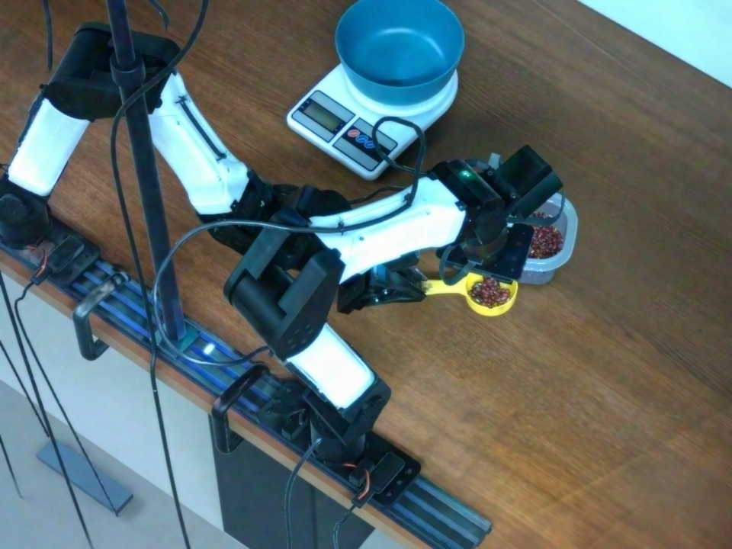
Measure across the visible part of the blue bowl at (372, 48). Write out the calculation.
Real span: about 16.1 cm
Edge pixels: (338, 53), (461, 53)
Apparent span = 461 - 338 = 123 px
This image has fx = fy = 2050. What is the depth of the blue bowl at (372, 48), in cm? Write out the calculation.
Distance from the camera = focal length * real span / apparent span = 2050 * 16.1 / 123 = 268.3 cm
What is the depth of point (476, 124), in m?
2.72
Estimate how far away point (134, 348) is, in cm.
250.3
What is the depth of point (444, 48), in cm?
272.8
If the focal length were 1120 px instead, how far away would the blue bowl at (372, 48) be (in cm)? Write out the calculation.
Distance from the camera = focal length * real span / apparent span = 1120 * 16.1 / 123 = 146.6 cm
